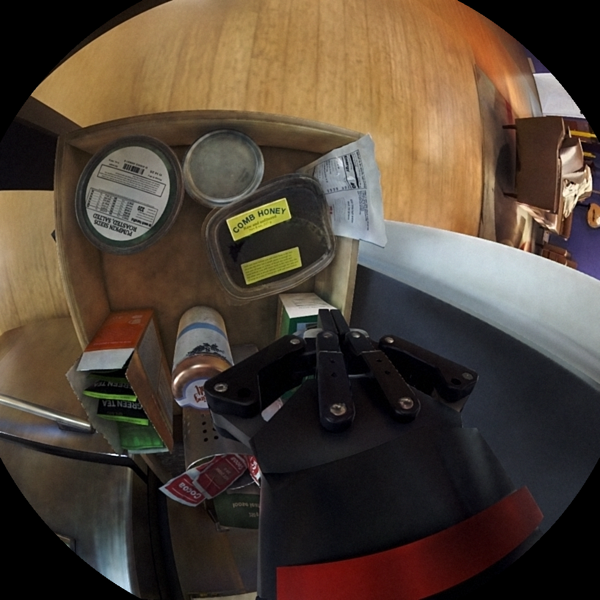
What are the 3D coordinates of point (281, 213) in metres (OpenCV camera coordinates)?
(-0.019, -0.091, 0.235)

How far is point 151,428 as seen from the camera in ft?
0.690

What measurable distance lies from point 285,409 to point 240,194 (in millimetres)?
206

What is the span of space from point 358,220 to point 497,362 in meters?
0.191

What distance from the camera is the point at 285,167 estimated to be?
276 mm

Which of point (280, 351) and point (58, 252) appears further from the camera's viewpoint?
point (58, 252)

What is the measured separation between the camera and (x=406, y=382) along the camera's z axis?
0.118m

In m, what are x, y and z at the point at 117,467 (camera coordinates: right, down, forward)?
(-0.292, 0.269, 0.221)

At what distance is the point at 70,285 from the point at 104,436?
0.167m

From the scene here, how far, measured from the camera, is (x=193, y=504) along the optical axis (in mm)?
231

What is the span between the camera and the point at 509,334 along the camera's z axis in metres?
0.126

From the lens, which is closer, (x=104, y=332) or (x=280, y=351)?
(x=280, y=351)

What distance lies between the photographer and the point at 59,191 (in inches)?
4.59

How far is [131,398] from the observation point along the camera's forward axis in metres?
0.171

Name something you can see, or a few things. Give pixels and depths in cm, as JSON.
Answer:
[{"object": "clear container", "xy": [252, 264], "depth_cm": 24.5}, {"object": "white packet", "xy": [342, 166], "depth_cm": 21.1}, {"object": "small can", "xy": [205, 337], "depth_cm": 22.5}, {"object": "red packet", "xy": [222, 479], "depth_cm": 25.9}]

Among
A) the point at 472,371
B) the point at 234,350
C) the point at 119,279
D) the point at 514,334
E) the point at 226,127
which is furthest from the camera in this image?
the point at 234,350

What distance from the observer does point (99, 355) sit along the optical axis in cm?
16.0

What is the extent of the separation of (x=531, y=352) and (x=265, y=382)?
0.605ft
